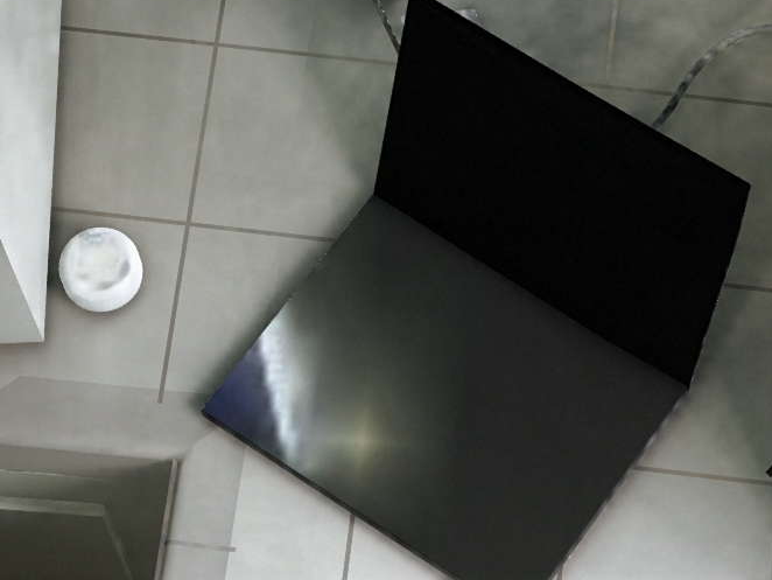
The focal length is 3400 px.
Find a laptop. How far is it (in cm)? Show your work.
Location: (533, 252)
Edge pixels: (358, 518), (602, 100)
Size in pixels = √((602 - 358)² + (518 - 100)²) = 484 px
True size ≈ 35.5 cm
Depth = focal length · true size / size in pixels = 3400 · 35.5 / 484 = 249.4 cm
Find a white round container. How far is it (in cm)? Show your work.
Location: (105, 273)
Edge pixels: (86, 231), (115, 309)
Size in pixels = √((115 - 86)² + (309 - 231)²) = 83 px
True size ≈ 6.2 cm
Depth = focal length · true size / size in pixels = 3400 · 6.2 / 83 = 254.0 cm
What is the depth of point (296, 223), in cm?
256.6
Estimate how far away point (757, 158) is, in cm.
258.3
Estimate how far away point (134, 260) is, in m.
2.521
